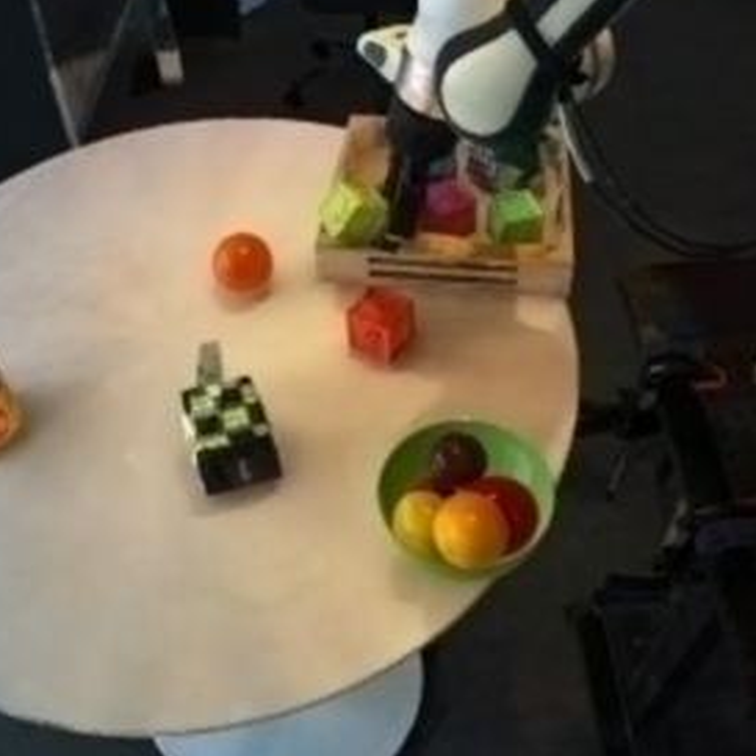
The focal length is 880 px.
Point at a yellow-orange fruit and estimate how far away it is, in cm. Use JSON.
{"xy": [461, 530], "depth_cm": 66.5}
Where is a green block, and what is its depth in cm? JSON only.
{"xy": [350, 217], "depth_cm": 99.5}
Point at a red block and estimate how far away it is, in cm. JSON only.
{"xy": [375, 336], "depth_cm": 93.4}
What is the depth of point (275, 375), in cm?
94.8
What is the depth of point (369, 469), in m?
0.86
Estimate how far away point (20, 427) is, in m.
0.88
